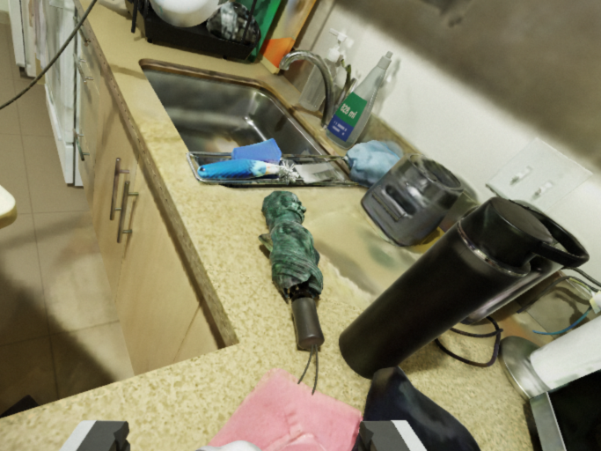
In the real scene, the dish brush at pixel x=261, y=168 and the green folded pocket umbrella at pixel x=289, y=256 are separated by 23.9 cm, point to point.
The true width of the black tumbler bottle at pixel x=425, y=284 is 7.3 cm.
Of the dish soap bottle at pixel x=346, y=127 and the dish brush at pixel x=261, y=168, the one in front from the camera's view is the dish brush.
